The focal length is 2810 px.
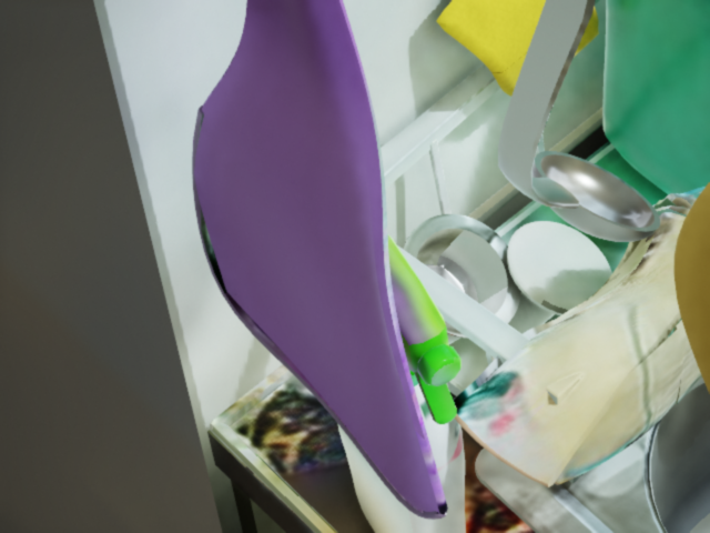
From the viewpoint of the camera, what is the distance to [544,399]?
51.82 inches

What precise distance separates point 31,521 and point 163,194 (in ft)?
2.270

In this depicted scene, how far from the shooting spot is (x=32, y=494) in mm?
1891

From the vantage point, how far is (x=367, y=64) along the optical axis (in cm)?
136.1

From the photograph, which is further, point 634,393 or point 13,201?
point 13,201

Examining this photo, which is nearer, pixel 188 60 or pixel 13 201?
pixel 188 60

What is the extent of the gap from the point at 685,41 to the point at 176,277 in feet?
0.911

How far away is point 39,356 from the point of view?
1636 millimetres

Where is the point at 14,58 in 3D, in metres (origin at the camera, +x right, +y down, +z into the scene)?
(-0.159, -0.097, 1.312)

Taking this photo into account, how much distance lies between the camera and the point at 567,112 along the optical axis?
1539mm

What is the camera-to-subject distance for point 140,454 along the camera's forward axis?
159.3 cm

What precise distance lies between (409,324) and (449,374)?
0.029 meters

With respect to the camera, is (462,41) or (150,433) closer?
(462,41)

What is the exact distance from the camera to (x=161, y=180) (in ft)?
4.252

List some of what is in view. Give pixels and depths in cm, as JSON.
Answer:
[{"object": "small steel ladle", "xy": [590, 184], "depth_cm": 105.1}]

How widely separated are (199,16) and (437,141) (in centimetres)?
22.2

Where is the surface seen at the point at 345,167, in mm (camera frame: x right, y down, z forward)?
(-4, -39, 1105)

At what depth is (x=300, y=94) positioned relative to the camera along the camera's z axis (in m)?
1.095
